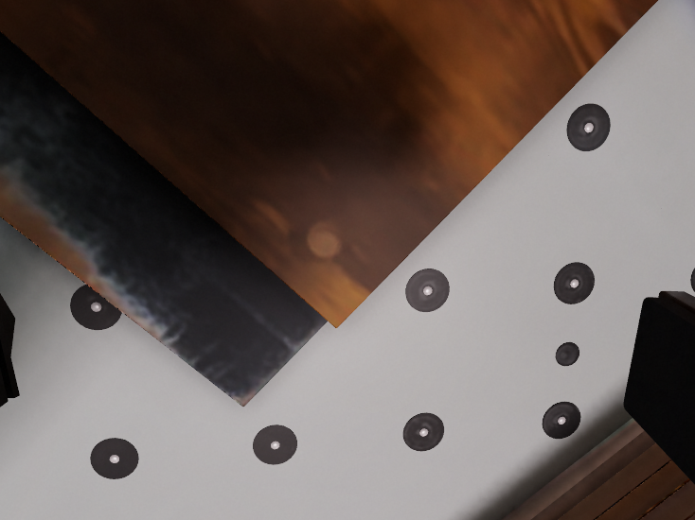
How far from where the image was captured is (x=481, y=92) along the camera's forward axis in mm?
216

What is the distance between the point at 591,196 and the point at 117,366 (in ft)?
0.722

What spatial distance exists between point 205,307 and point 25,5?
0.124 meters

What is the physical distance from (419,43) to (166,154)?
10.2cm

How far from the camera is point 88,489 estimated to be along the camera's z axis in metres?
0.246

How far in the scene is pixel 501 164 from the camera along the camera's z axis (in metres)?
0.242

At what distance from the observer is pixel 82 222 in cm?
21.7

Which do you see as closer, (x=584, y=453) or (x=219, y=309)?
(x=219, y=309)

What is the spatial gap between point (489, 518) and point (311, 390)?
0.387ft

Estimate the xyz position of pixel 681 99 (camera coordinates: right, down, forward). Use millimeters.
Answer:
(147, -71, 247)

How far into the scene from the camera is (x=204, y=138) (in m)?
0.205

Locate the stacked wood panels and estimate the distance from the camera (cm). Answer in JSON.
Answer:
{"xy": [634, 479], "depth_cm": 24.8}

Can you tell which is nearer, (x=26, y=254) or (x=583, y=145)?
(x=26, y=254)

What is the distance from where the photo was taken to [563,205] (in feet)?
0.821

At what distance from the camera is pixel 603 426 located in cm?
28.0

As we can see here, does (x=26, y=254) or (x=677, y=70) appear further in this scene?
(x=677, y=70)

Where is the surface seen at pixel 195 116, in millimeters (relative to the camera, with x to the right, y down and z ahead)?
(-55, -52, 202)

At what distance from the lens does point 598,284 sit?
0.262 meters
